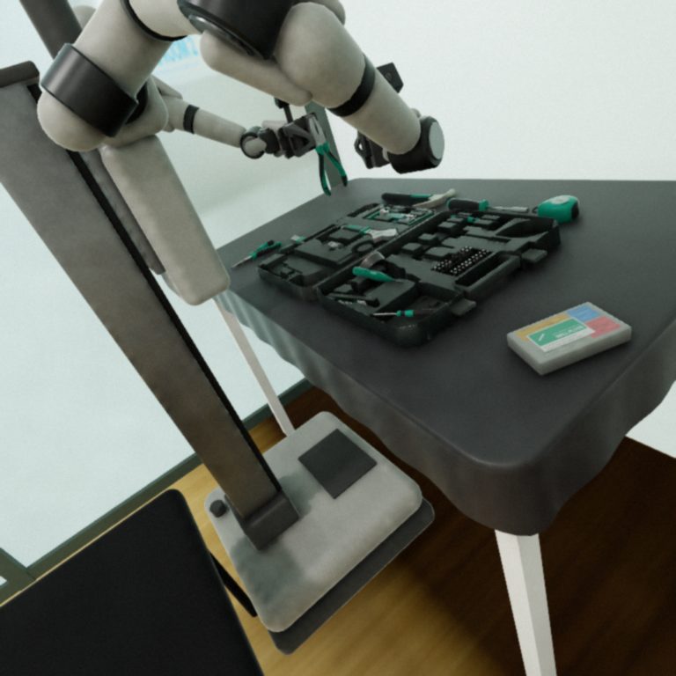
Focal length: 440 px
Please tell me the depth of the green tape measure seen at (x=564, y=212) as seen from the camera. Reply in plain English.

About 76.5 cm.

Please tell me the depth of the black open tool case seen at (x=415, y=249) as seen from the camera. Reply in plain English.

About 81.5 cm.

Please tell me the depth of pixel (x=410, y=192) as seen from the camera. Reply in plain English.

About 121.0 cm.

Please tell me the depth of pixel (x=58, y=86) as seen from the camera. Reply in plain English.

About 52.0 cm.

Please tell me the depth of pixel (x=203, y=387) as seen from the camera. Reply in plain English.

About 87.9 cm.

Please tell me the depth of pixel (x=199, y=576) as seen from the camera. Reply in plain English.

About 73.0 cm.

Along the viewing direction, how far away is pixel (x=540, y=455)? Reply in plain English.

Depth: 42.0 cm.

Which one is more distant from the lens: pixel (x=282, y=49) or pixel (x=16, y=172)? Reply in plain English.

Looks like pixel (x=16, y=172).

